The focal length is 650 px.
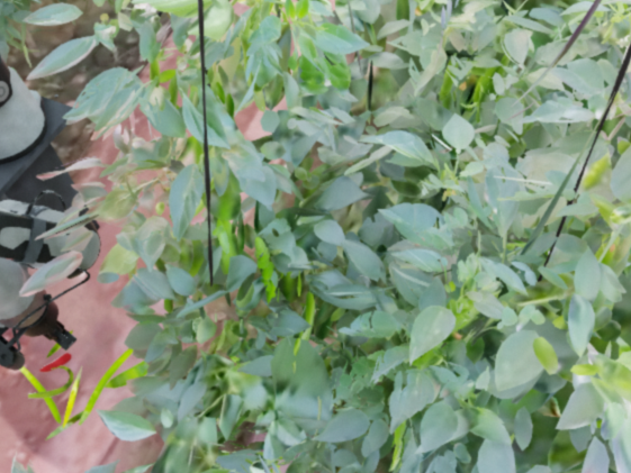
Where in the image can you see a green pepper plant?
[295,412]

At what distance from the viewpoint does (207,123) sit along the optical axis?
597 millimetres

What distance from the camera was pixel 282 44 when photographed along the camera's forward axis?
829 millimetres

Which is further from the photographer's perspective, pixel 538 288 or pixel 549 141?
pixel 549 141

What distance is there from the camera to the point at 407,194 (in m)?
0.984

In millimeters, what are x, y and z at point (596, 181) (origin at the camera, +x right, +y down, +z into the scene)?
(284, -55, 652)

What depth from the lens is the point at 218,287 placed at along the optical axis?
3.011ft

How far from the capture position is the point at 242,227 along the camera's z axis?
78.1 cm

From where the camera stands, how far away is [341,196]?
762mm

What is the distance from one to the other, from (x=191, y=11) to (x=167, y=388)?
0.529 m

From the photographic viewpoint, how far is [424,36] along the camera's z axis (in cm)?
81.3

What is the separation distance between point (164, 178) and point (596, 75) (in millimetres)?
524

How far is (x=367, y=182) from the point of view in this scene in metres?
0.891

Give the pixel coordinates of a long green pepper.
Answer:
[108,373]

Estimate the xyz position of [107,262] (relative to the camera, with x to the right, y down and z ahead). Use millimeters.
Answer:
(-237, 30, 747)

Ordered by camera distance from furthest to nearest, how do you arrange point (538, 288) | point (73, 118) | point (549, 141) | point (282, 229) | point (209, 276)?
point (549, 141), point (282, 229), point (209, 276), point (73, 118), point (538, 288)

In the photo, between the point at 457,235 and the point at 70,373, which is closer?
the point at 457,235

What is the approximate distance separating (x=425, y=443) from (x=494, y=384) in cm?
8.6

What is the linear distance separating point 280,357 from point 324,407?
0.259 feet
